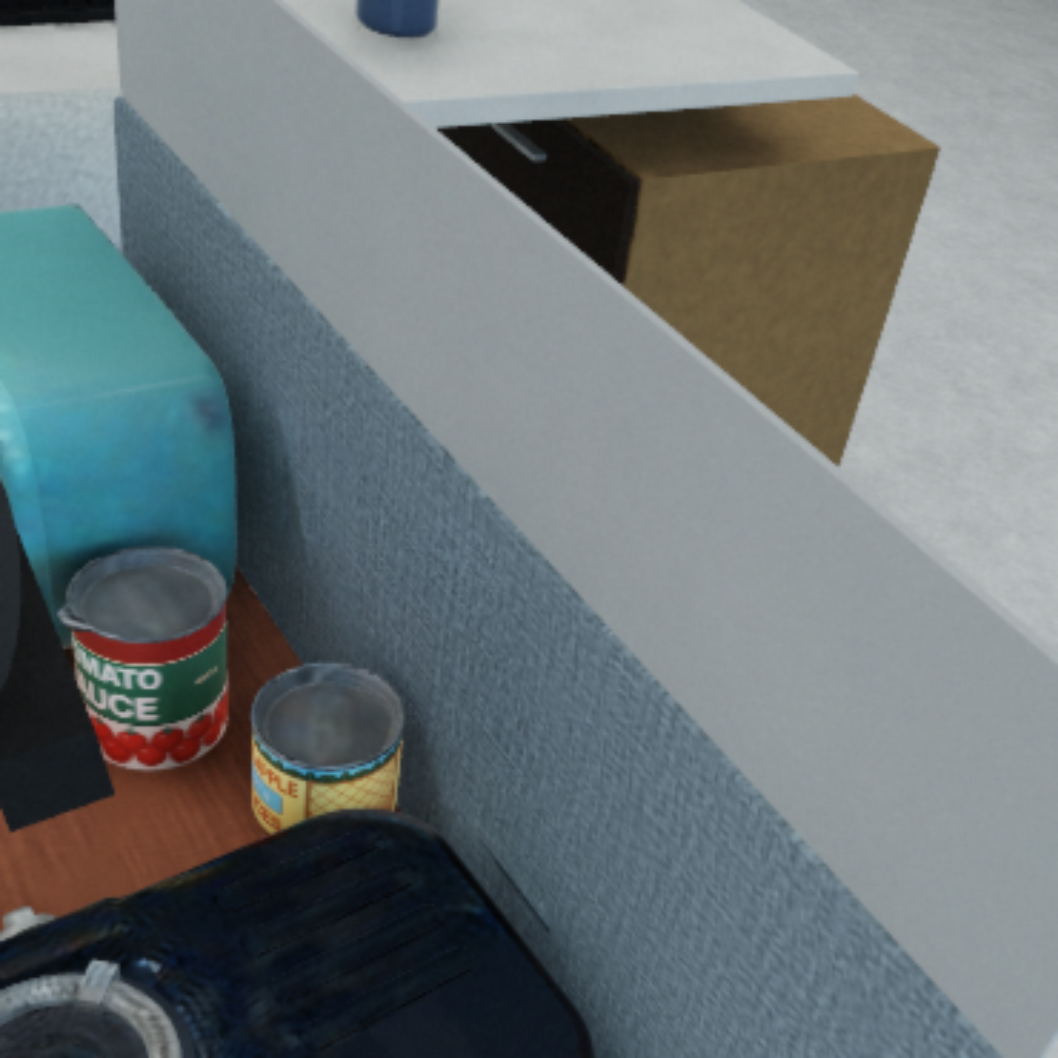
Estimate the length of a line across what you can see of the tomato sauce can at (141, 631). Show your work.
True span ≈ 10.3 cm
Endpoints: (140, 546), (145, 771)
Span in pixels = √((145 - 140)² + (771 - 546)²) = 225 px
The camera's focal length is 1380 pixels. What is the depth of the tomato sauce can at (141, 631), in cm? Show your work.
Depth = focal length × true span / span in pixels = 1380 × 10.3 / 225 = 63.2 cm
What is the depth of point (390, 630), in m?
0.626
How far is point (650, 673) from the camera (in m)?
0.465
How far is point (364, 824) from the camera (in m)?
0.584
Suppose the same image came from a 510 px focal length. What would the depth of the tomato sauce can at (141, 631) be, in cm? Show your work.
Depth = focal length × true span / span in pixels = 510 × 10.3 / 225 = 23.3 cm
